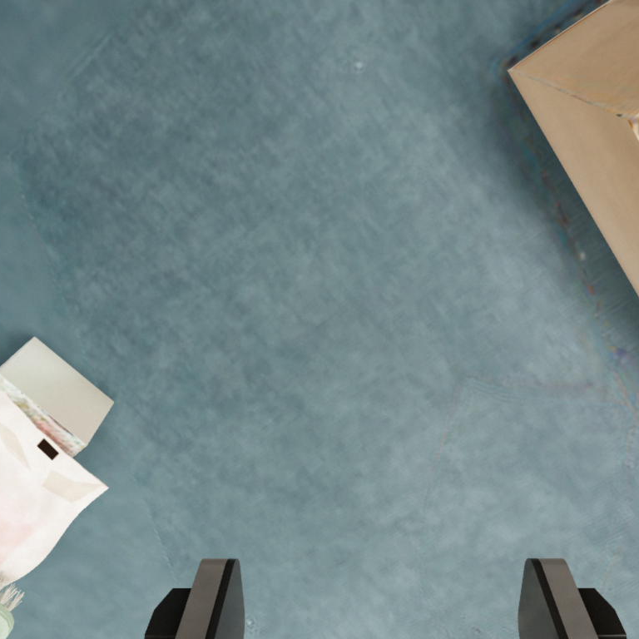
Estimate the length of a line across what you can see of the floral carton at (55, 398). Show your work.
Physical size: about 5.9 cm
Edges: (8, 359), (95, 432)
Size in the image = sqrt((95 - 8)^2 + (432 - 359)^2) = 114 px
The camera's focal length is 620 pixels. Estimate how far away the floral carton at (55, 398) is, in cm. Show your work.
Distance = focal length * physical size / size in the image = 620 * 5.9 / 114 = 32.1 cm
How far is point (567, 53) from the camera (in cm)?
23.4
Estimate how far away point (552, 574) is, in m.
0.116
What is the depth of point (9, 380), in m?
0.316
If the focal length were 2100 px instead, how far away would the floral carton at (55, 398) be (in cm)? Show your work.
Distance = focal length * physical size / size in the image = 2100 * 5.9 / 114 = 108.7 cm
